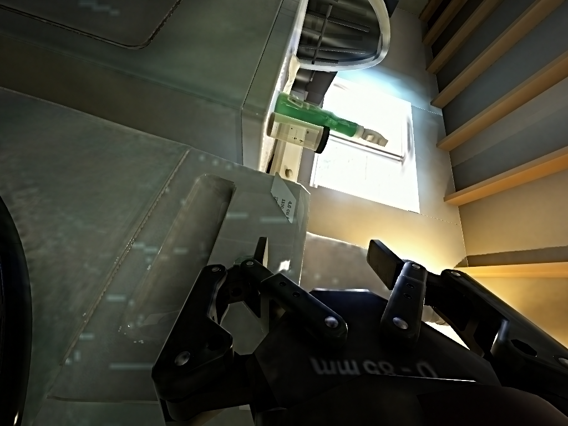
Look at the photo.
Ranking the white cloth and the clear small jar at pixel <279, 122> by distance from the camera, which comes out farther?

white cloth

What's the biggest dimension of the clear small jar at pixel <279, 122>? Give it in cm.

9.5

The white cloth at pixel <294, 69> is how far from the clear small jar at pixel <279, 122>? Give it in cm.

27.4

